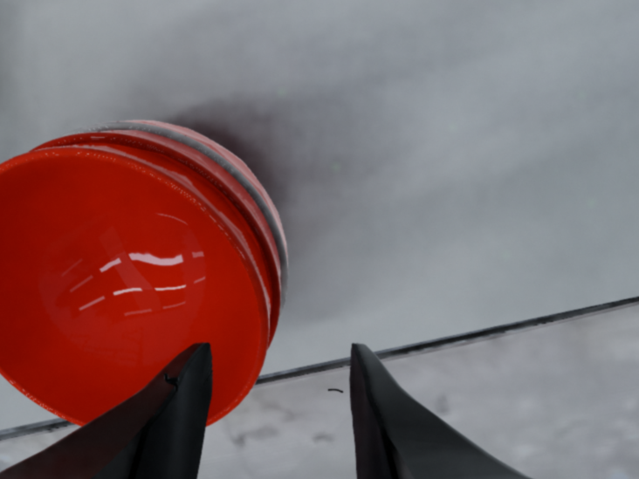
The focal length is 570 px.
estimated depth of the red-white bowl at pixel column 203, row 142: 7.9 inches
the spot at pixel column 180, row 78 depth estimate: 9.8 inches
the spot at pixel column 637, row 52 camera distance: 8.8 inches
dist the red-white bowl at pixel column 203, row 142 to the spot at pixel column 637, row 52: 6.8 inches
deeper object, the spot at pixel column 364, row 365 vs the spot at pixel column 106, row 390: the spot at pixel column 106, row 390
the spot at pixel column 146, row 143/the spot at pixel column 477, row 125 closer to camera: the spot at pixel column 146, row 143
the spot at pixel column 261, row 106 camera range: 9.8 inches
